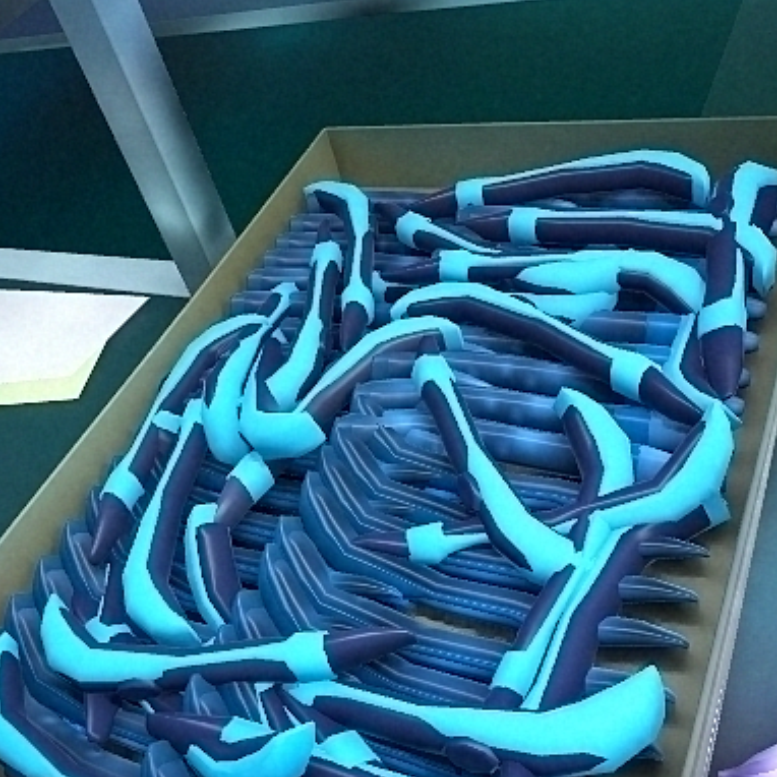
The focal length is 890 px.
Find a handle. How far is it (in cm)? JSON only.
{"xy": [643, 373], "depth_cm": 44.9}
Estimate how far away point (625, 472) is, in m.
0.43
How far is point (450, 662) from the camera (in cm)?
40.2
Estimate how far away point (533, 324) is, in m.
0.50
